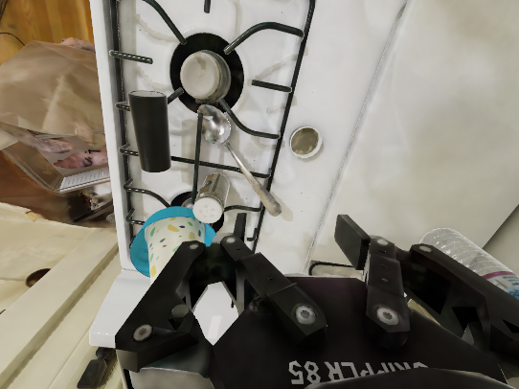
**Question:** Please estimate the fingertips' distance from the small white cylinder located at (x=308, y=145).
**Answer:** 17.9cm in a straight line.

**Question:** Could you estimate how far the black stove grate located at (x=301, y=33) is from the fingertips of the gripper?
**Answer:** Something like 20.8cm.

**Question:** Please estimate the fingertips' distance from the shaker jar located at (x=218, y=189).
**Answer:** The gap is 16.2cm.

**Question:** I need the approach-axis distance from the fingertips to the blue bowl located at (x=140, y=262).
**Answer:** Looks like 11.2cm.

**Question:** Exercise: find the lateral displacement from the fingertips to the burner cap located at (x=205, y=87).
**Answer:** My estimate is 9.2cm to the left.

